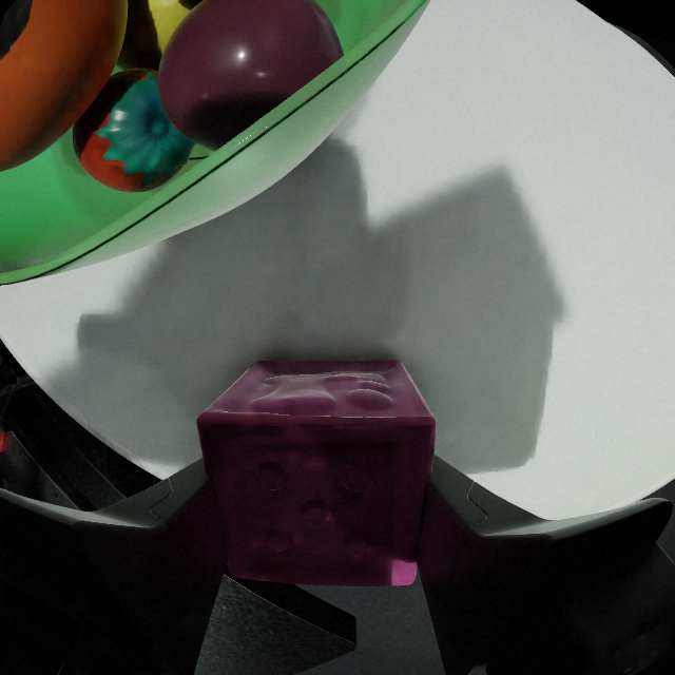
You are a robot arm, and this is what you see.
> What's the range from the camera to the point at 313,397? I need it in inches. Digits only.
3.3
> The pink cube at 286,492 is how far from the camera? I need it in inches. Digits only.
3.1
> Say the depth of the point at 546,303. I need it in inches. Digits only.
4.7
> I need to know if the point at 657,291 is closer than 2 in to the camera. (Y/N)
N
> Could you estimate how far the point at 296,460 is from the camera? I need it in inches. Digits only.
3.0
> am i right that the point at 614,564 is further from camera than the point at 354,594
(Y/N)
N
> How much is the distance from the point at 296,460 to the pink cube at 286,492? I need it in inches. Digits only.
0.4
